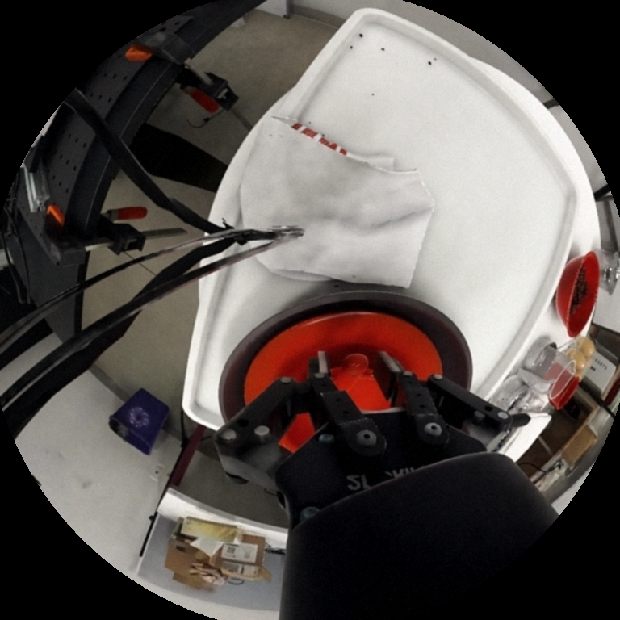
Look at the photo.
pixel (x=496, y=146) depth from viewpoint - 6.2in
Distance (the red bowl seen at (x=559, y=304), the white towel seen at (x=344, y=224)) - 16.0in
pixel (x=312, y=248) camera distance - 7.9in
